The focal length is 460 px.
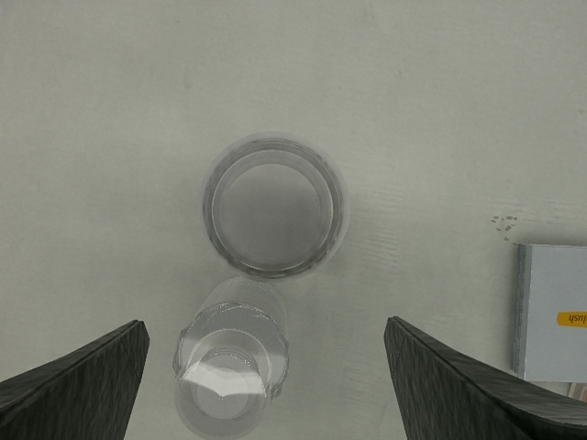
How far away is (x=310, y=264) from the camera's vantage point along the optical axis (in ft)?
0.375

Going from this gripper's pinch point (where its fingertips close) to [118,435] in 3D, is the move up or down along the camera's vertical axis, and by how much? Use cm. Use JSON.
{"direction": "down", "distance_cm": 3.0}

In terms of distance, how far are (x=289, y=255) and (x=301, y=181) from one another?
0.016 m

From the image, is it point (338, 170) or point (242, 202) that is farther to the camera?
point (338, 170)

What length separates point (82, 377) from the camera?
0.101m

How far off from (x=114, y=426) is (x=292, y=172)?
0.269 ft

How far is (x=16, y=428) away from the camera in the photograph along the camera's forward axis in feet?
0.256

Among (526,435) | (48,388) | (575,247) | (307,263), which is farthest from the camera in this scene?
(575,247)

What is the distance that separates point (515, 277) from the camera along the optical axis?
10.01 inches

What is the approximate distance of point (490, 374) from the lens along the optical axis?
0.296ft

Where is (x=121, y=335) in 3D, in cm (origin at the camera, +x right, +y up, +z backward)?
(-4.6, -3.1, -12.3)

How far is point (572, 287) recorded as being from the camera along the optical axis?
24.0 centimetres

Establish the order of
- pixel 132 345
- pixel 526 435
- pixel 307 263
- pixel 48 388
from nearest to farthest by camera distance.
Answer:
pixel 526 435
pixel 48 388
pixel 307 263
pixel 132 345

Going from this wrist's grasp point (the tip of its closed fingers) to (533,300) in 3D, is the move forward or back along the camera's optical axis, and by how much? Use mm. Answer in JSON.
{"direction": "forward", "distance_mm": 100}

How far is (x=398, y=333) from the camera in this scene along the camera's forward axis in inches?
5.13

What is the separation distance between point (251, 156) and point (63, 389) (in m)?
0.061

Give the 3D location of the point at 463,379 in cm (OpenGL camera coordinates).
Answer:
(3.3, -3.1, -8.9)

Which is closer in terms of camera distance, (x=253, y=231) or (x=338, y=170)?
(x=253, y=231)

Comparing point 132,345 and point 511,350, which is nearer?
point 132,345

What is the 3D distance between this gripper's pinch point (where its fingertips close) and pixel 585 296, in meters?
0.190

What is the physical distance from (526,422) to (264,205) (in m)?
0.059

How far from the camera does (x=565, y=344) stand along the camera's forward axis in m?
0.241

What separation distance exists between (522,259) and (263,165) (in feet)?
0.665

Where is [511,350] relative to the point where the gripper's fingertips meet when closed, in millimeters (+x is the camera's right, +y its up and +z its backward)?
(130, -45, -116)

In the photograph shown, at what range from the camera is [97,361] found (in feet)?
0.357

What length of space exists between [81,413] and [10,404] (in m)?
0.026

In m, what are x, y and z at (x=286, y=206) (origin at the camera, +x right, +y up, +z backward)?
(-0.001, 0.003, -0.097)
